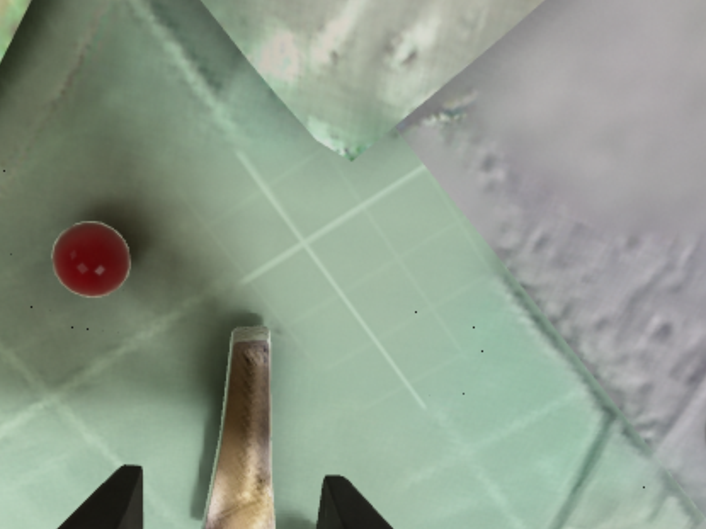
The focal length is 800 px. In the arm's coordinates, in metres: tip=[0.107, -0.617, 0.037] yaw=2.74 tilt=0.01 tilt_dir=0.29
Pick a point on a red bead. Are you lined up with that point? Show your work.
Red bead: pixel (82, 245)
Going straight down, the gripper lands at: (234, 439)
Offset right in the picture ≈ -0.022 m
Offset up in the picture ≈ 0.034 m
Picture right, in the arm's axes = (cos(yaw), sin(yaw)) = (cos(2.74), sin(2.74)) = (-0.920, 0.391)
Picture up, in the arm's axes = (-sin(yaw), cos(yaw)) = (-0.391, -0.920)
Move = offset right × picture right + offset up × picture up = -0.022 × (-0.920, 0.391) + 0.034 × (-0.391, -0.920) = (0.007, -0.040) m
Target = tip + move = (0.107, -0.617) + (0.007, -0.040) = (0.114, -0.657) m
Length of the move = √(0.007² + (-0.040)²) = 0.041 m
Lined up (within 0.02 m)? 0.041 ≥ 0.02, so no
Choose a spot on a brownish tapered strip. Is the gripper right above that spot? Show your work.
Brownish tapered strip: pixel (235, 519)
Going straight down, the gripper lands at: (234, 439)
Offset right in the picture ≈ 0.001 m
Offset up in the picture ≈ -0.017 m
Picture right, in the arm's axes = (cos(yaw), sin(yaw)) = (cos(2.74), sin(2.74)) = (-0.920, 0.391)
Picture up, in the arm's axes = (-sin(yaw), cos(yaw)) = (-0.391, -0.920)
Move = offset right × picture right + offset up × picture up = 0.001 × (-0.920, 0.391) + (-0.017) × (-0.391, -0.920) = (0.006, 0.016) m
Target = tip + move = (0.107, -0.617) + (0.006, 0.016) = (0.113, -0.601) m
Length of the move = √(0.006² + 0.016²) = 0.017 m
Lined up (within 0.02 m)? 0.017 < 0.02, so yes
